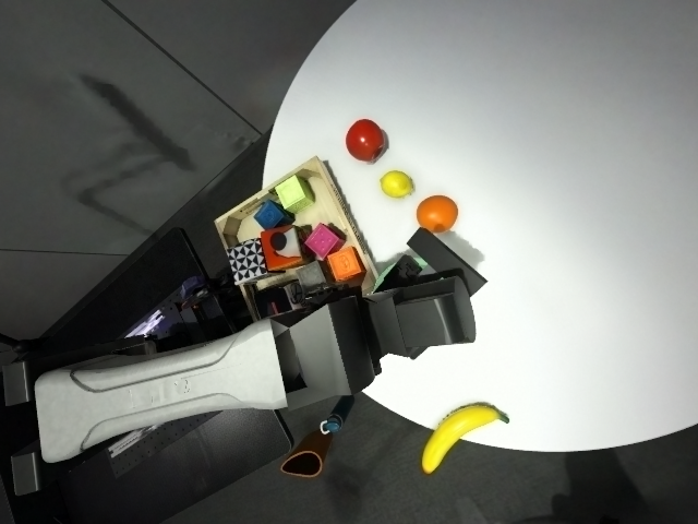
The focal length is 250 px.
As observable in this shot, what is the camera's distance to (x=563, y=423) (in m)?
0.442

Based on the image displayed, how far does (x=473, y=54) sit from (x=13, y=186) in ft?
5.381

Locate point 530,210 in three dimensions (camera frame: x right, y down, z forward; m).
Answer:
(0.332, -0.095, 0.465)

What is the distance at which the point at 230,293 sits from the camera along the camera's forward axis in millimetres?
652

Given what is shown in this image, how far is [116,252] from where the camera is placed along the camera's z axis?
1620 mm

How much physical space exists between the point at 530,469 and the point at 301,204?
142.7 cm

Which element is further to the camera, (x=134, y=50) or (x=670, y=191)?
(x=134, y=50)

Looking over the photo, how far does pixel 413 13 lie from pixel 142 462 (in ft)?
3.974

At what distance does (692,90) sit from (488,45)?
12.92 inches

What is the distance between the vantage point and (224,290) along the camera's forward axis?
626 mm

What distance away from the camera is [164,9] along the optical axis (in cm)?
81.7

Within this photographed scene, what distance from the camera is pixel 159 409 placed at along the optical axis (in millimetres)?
183

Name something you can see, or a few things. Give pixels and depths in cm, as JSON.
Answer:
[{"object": "yellow toy banana", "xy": [478, 418], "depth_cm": 44.8}, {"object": "brown container", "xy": [302, 459], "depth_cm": 123.0}, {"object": "orange toy fruit", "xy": [438, 216], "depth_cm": 44.3}, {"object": "orange-red picture block", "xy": [285, 245], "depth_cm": 50.0}, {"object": "lime green block", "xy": [295, 195], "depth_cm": 53.1}, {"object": "red toy apple", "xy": [362, 141], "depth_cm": 48.1}]

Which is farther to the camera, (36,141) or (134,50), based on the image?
(36,141)

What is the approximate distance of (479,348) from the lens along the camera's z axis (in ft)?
1.575

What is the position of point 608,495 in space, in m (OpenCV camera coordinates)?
(1.022, 0.919, 1.006)

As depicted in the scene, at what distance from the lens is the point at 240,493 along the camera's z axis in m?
1.437

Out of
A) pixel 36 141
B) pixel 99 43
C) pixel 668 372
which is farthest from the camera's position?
pixel 36 141
